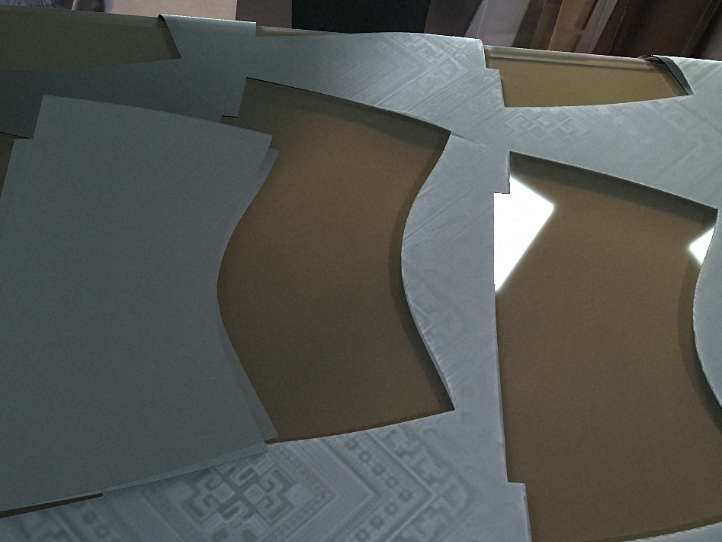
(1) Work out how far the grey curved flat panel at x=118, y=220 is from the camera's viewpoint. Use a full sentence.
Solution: The depth of the grey curved flat panel at x=118, y=220 is 19.8 inches.
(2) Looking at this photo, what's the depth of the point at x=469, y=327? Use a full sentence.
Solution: Along the camera's viewing axis, the point at x=469, y=327 is 19.4 inches out.
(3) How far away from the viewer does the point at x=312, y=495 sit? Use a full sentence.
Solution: The point at x=312, y=495 is at a depth of 17.2 inches.
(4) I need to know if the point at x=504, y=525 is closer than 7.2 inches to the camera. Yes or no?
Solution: no
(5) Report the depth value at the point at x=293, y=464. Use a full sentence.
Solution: The point at x=293, y=464 sits 17.5 inches from the camera.
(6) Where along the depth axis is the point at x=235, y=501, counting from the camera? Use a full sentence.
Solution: The point at x=235, y=501 has a depth from the camera of 17.0 inches.
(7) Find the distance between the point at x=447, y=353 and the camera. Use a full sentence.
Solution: In this image, the depth of the point at x=447, y=353 is roughly 19.0 inches.
